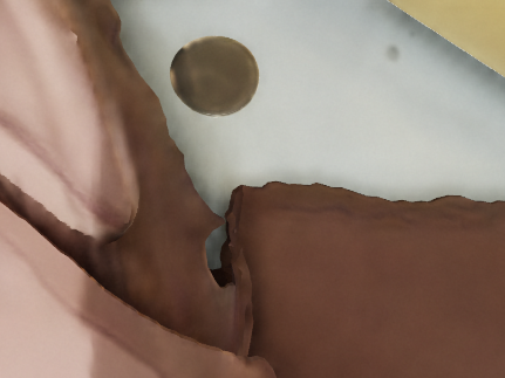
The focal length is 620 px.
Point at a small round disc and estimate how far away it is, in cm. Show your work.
Position in the image: (199, 69)
Edge pixels: (171, 81), (258, 71)
Span in pixels = sqrt((258 - 171)^2 + (81 - 71)^2) = 88 px
Real span: about 2.6 cm
Depth = focal length * real span / span in pixels = 620 * 2.6 / 88 = 18.3 cm
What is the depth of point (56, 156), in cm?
13.5
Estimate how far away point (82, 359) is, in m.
0.125
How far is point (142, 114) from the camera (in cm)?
15.7
